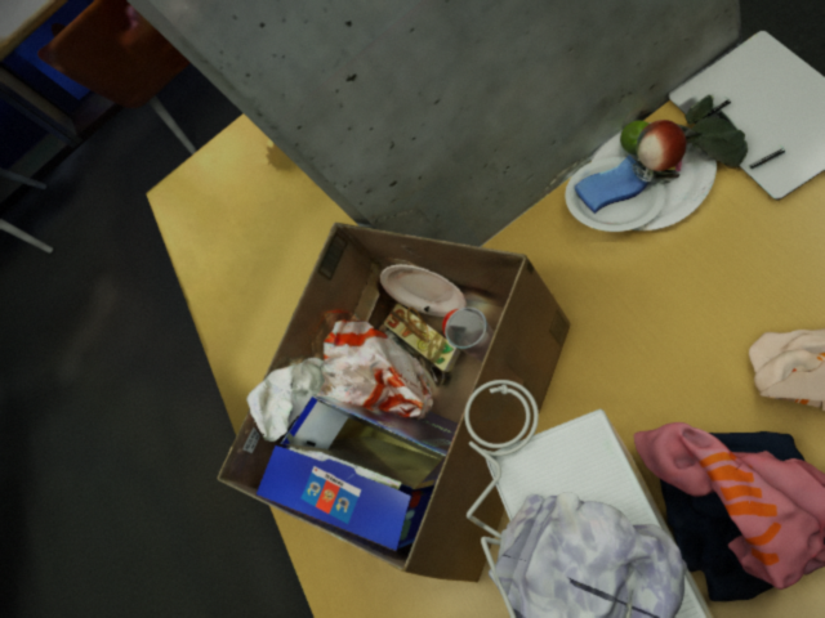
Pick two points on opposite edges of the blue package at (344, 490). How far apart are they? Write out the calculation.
Physical span ≈ 9.1 cm
Edges: (332, 525), (354, 464)
Span in the image = √((354 - 332)² + (525 - 464)²) = 65 px
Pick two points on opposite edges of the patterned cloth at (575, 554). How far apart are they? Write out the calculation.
Physical span ≈ 18.6 cm
Edges: (499, 554), (680, 554)
Span in the image = 680 - 499 = 181 px
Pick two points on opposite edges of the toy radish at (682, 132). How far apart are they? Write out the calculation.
Physical span ≈ 17.0 cm
Edges: (640, 133), (742, 131)
Span in the image = √((742 - 640)² + (133 - 131)²) = 102 px
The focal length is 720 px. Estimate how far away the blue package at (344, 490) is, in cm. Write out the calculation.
Depth = focal length × physical span / span in the image = 720 × 9.1 / 65 = 100.8 cm
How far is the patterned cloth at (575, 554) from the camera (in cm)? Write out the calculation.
Depth = focal length × physical span / span in the image = 720 × 18.6 / 181 = 74.0 cm
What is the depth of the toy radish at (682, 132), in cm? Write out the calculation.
Depth = focal length × physical span / span in the image = 720 × 17.0 / 102 = 120.0 cm
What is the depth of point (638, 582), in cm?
72.3
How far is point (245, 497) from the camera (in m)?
2.32
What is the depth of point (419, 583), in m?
1.20
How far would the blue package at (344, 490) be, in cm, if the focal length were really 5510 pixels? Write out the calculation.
Depth = focal length × physical span / span in the image = 5510 × 9.1 / 65 = 771.4 cm
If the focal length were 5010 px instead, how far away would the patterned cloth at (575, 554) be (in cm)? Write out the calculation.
Depth = focal length × physical span / span in the image = 5010 × 18.6 / 181 = 514.8 cm
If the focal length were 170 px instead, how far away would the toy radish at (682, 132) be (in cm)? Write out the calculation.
Depth = focal length × physical span / span in the image = 170 × 17.0 / 102 = 28.3 cm
